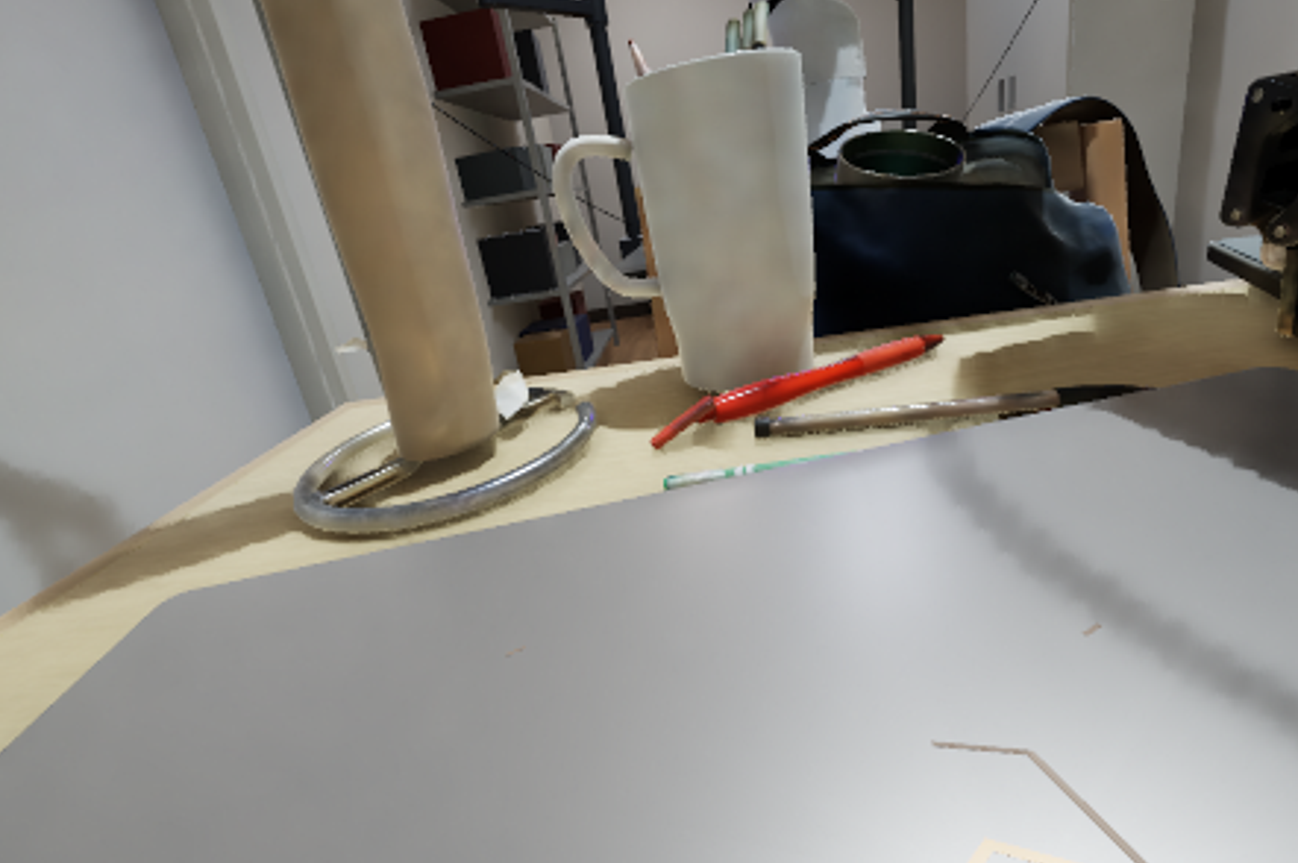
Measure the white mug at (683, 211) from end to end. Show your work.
Actual size ≈ 15.0 cm
Opposite edges: (673, 65), (696, 387)
Size in pixels = √((696 - 673)² + (387 - 65)²) = 323 px
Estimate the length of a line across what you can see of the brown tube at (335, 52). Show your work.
Actual size ≈ 4.7 cm
Opposite edges: (282, 70), (410, 29)
Size in pixels = √((410 - 282)² + (70 - 29)²) = 134 px
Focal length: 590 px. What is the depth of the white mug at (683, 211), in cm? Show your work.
Distance from the camera = focal length · actual size / size in pixels = 590 · 15.0 / 323 = 27.4 cm
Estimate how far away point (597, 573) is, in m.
0.141
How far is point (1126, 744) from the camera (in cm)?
8.3
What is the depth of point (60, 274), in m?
1.009
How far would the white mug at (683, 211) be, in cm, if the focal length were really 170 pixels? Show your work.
Distance from the camera = focal length · actual size / size in pixels = 170 · 15.0 / 323 = 7.9 cm
